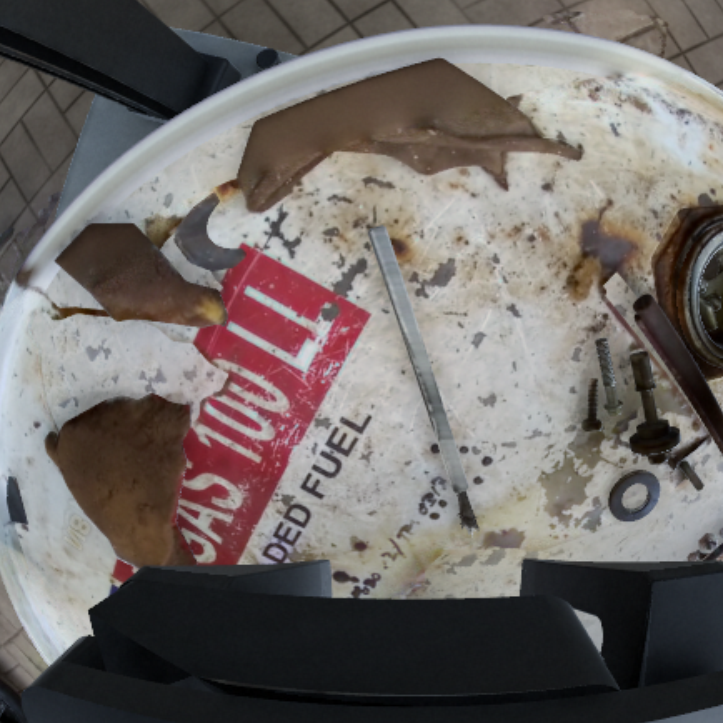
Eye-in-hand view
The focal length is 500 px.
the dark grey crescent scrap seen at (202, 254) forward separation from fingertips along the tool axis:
6.1 centimetres
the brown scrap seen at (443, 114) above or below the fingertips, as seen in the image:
above
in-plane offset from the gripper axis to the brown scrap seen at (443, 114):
right 0.8 centimetres, up 16.3 centimetres
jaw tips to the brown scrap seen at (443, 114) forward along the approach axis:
4.8 centimetres
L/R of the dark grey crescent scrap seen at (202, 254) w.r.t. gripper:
left
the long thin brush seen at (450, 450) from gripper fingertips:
8.0 centimetres
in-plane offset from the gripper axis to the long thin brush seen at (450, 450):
right 1.2 centimetres, up 2.5 centimetres
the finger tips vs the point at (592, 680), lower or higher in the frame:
higher
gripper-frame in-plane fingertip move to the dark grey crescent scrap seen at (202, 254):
left 9.3 centimetres, up 11.1 centimetres
